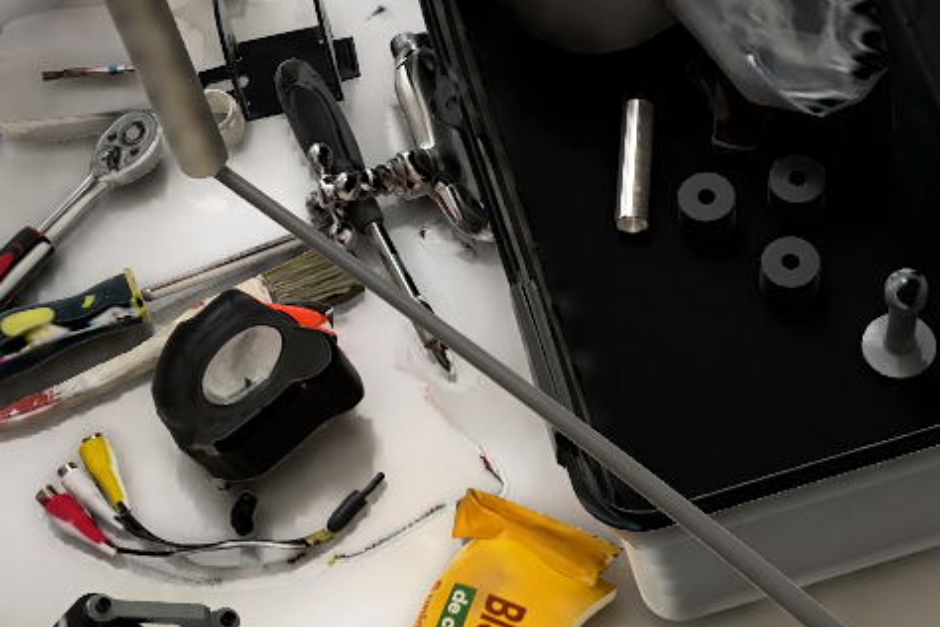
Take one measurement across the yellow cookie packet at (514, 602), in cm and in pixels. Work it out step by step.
Real span ≈ 6.4 cm
Opposite edges: (440, 576), (579, 626)
Span in the image = √((579 - 440)² + (626 - 576)²) = 148 px
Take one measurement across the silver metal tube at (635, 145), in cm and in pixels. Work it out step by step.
Real span ≈ 6.8 cm
Opposite edges: (630, 232), (639, 99)
Span in the image = √((639 - 630)² + (232 - 99)²) = 133 px
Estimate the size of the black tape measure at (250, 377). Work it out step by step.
Real span ≈ 9.0 cm
Opposite edges: (172, 436), (332, 316)
Span in the image = √((332 - 172)² + (436 - 316)²) = 200 px
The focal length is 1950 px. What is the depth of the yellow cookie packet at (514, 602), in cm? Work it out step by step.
Distance = focal length × real span / span in the image = 1950 × 6.4 / 148 = 84.3 cm
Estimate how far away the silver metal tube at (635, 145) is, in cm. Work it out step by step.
Distance = focal length × real span / span in the image = 1950 × 6.8 / 133 = 99.7 cm
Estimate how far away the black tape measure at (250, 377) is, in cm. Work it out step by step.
Distance = focal length × real span / span in the image = 1950 × 9.0 / 200 = 87.8 cm
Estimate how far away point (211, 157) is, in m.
0.673
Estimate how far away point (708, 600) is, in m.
0.829
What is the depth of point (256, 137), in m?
0.978
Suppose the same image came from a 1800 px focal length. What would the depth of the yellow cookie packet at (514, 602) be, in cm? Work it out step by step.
Distance = focal length × real span / span in the image = 1800 × 6.4 / 148 = 77.8 cm
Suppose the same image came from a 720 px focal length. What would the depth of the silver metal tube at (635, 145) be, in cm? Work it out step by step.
Distance = focal length × real span / span in the image = 720 × 6.8 / 133 = 36.8 cm
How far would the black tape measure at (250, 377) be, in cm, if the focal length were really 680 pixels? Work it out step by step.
Distance = focal length × real span / span in the image = 680 × 9.0 / 200 = 30.6 cm
